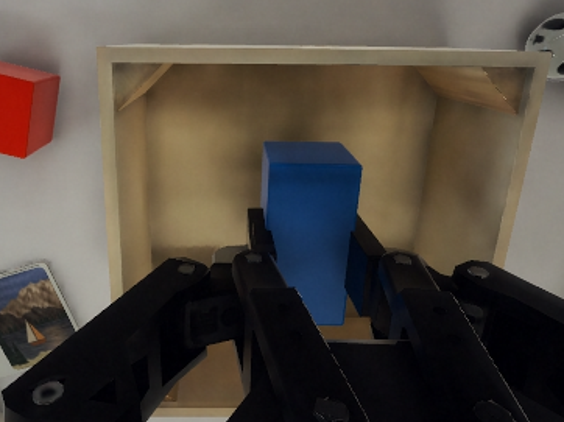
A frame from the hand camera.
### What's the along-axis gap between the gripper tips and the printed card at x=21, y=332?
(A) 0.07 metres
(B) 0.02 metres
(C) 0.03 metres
(C)

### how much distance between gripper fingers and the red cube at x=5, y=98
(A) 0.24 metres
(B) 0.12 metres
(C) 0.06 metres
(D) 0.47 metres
(B)

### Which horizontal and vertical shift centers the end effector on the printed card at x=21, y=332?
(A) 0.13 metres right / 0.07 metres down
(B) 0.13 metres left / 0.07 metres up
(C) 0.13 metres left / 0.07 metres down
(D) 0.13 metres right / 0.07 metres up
(C)

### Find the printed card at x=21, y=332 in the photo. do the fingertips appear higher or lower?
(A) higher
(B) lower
(A)

